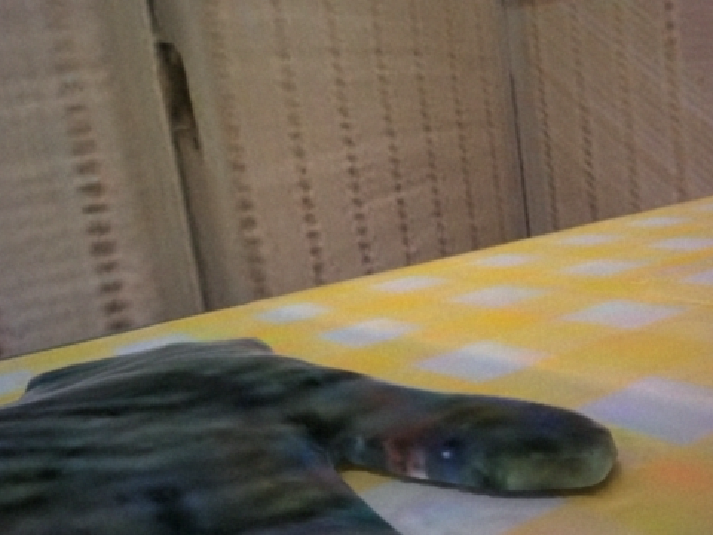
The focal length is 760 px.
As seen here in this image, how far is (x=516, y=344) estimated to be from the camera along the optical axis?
206 mm

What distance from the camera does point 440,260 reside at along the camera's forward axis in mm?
367

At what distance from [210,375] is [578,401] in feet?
0.249

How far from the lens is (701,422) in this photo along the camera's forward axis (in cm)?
13.9

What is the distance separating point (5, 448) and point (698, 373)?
0.137 metres

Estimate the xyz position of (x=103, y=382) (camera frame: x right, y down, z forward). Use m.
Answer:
(-0.053, 0.024, 0.158)

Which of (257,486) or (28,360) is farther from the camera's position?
(28,360)

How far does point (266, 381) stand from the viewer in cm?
15.1

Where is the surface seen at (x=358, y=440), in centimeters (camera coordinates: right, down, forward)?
(0.0, 3.1, 13.7)

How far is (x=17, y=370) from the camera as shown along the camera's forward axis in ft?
0.834

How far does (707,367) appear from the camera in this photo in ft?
0.548

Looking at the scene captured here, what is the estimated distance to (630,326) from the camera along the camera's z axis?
208mm

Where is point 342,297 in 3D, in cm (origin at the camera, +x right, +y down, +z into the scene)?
(-0.6, 1.2, 30.5)

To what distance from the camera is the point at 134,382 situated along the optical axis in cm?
15.3

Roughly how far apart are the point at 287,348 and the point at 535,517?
0.132 metres

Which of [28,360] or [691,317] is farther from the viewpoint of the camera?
[28,360]

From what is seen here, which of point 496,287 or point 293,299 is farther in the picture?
point 293,299

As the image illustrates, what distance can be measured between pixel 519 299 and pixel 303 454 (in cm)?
14.9

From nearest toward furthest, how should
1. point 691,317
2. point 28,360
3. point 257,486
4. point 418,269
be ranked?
point 257,486 < point 691,317 < point 28,360 < point 418,269

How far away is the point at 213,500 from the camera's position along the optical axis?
113 millimetres

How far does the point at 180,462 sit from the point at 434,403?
0.158 feet

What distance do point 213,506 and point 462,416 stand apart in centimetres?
4.5

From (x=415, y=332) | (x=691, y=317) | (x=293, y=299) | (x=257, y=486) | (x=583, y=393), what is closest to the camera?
(x=257, y=486)
